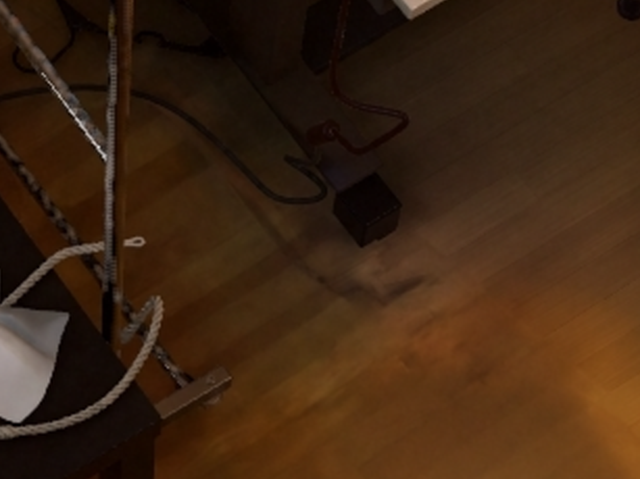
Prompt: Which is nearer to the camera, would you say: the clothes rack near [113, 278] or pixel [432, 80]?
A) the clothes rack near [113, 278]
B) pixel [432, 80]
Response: A)

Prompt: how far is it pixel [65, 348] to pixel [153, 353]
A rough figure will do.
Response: 0.4 meters

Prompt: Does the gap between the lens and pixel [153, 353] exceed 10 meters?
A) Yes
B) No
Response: B)

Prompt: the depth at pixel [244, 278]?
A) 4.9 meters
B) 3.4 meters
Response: A)

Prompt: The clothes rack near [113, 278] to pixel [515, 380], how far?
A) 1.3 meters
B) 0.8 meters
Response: B)

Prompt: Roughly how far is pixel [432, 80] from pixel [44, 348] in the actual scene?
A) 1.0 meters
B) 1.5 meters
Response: A)

